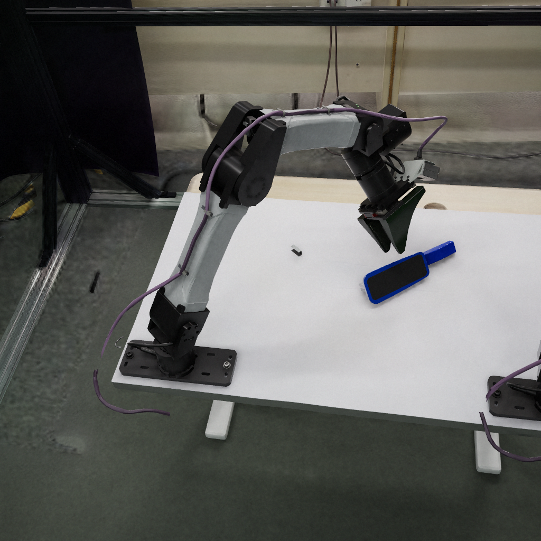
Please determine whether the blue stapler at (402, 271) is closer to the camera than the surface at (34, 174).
Yes.
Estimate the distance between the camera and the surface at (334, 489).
1.58 meters.
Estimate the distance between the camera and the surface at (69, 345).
1.94 meters.
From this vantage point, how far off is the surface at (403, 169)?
1.13 meters.
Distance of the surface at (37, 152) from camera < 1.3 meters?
No.
